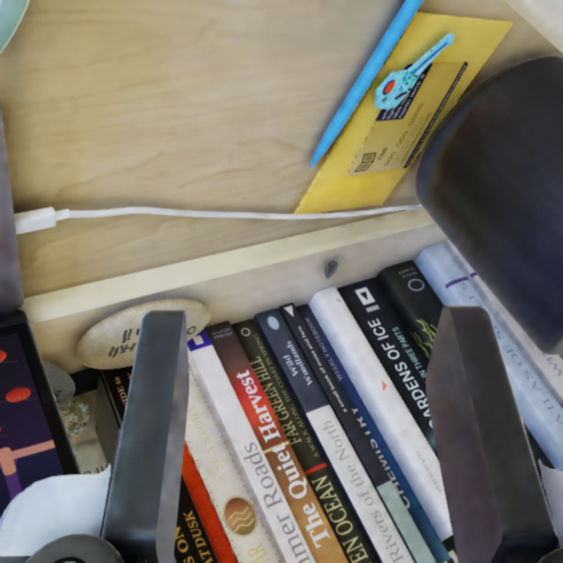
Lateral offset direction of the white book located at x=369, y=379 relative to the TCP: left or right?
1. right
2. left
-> 1
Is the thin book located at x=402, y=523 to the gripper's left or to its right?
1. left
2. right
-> 2
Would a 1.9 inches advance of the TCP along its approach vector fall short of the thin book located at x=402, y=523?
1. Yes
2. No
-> 1
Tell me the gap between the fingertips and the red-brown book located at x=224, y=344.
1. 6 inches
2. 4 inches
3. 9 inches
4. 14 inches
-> 4
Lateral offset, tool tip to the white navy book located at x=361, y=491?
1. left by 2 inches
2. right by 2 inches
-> 2
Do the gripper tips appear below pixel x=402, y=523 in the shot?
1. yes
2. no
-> 2
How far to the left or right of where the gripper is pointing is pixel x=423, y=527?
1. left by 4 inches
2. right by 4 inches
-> 2
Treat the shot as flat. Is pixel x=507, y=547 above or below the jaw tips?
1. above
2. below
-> 2
